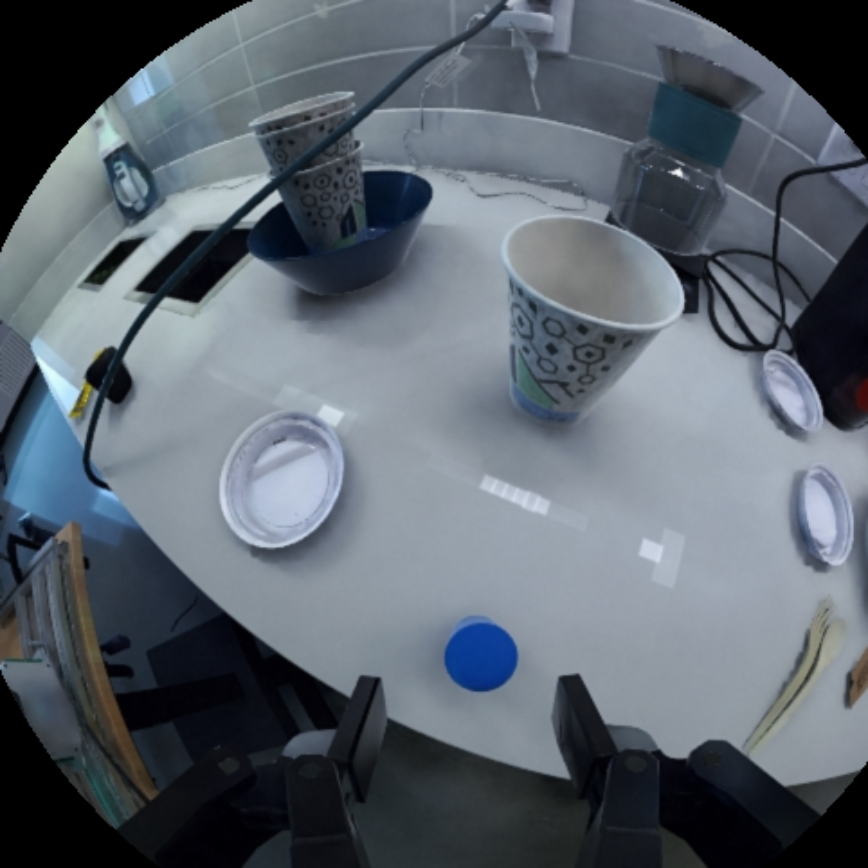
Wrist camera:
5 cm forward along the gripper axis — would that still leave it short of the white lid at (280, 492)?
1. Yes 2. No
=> 1
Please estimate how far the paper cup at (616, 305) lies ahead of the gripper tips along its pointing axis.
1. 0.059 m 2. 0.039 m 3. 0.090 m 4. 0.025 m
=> 3
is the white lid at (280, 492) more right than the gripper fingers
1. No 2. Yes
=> 1
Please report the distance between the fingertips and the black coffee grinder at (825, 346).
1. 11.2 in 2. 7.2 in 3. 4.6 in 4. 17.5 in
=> 4
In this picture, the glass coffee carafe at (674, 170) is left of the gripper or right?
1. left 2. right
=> 2
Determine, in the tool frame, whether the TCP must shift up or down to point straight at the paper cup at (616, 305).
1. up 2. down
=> 1
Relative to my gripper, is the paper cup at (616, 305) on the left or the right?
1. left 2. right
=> 2
